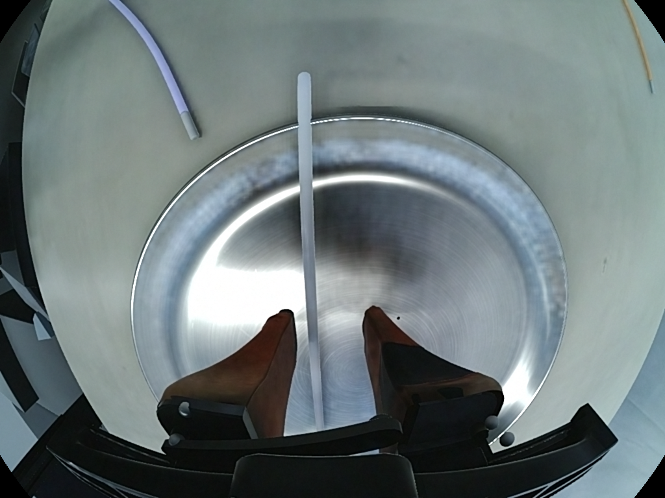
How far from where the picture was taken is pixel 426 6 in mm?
95

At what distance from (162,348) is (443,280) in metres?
0.163

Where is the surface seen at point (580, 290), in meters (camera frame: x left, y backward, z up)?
(-0.180, -0.135, -0.030)

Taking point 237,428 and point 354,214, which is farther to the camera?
point 354,214

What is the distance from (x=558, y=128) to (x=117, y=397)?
15.10 inches

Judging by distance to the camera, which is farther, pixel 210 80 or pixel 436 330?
pixel 436 330

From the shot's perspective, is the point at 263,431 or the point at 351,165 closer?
the point at 263,431

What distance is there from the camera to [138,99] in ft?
0.344

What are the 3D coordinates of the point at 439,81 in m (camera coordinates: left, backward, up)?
(-0.052, -0.106, 0.082)

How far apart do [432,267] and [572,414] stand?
11.30 inches

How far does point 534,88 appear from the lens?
0.342 feet

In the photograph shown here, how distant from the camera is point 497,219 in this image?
4.66 inches

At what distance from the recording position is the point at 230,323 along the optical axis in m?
0.134

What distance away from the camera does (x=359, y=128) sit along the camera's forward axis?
96 mm

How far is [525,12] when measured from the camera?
9.0 cm

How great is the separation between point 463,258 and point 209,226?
4.95 inches

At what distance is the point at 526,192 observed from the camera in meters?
0.099
